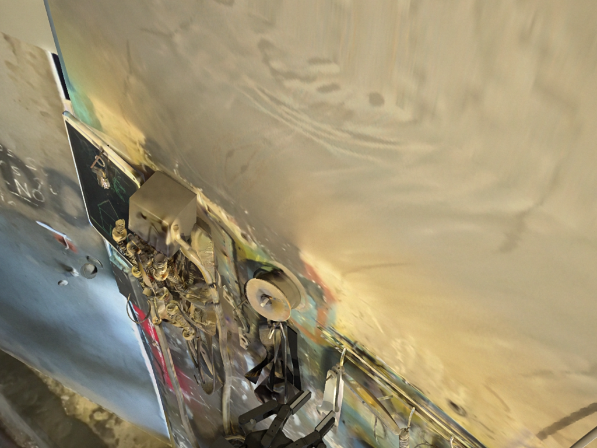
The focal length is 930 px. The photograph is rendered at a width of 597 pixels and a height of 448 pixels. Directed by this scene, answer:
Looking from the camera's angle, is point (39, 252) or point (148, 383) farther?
point (148, 383)

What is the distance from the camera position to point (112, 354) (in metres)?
2.297

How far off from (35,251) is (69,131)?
0.631 m

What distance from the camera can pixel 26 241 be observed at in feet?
6.492

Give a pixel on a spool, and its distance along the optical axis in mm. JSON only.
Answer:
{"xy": [284, 296], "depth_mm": 1220}

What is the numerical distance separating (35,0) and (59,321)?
3.894 feet

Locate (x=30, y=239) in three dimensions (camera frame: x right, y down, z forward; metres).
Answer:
(-0.566, 0.033, 1.959)

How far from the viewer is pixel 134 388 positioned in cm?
241.8

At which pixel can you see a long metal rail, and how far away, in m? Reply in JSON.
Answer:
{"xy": [431, 414], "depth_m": 1.171}

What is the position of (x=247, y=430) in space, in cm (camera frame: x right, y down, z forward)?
(-7.0, 28.4, 127.5)

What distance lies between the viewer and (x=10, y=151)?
1.680m

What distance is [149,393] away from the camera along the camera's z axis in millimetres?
2395

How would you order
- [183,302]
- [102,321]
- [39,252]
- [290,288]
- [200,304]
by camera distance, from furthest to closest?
1. [102,321]
2. [39,252]
3. [183,302]
4. [200,304]
5. [290,288]

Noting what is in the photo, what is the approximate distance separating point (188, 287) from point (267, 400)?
253 millimetres

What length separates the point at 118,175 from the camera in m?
1.389

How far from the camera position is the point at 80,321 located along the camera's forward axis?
2214 millimetres

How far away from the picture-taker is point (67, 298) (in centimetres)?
213.0

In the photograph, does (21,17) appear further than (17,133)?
No

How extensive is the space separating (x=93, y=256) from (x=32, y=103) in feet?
1.433
